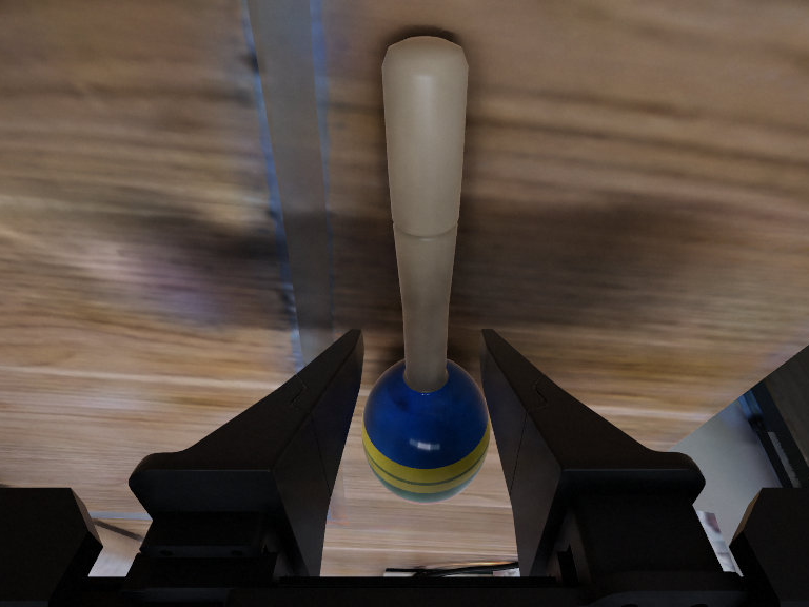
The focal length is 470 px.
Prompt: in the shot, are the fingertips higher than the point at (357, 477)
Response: yes

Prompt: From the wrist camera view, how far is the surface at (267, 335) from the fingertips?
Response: 7.9 cm

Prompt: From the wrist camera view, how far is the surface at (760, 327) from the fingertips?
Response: 14.6 cm

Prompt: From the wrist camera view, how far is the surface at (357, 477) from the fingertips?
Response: 21.4 cm

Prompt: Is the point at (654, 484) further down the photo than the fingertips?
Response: yes

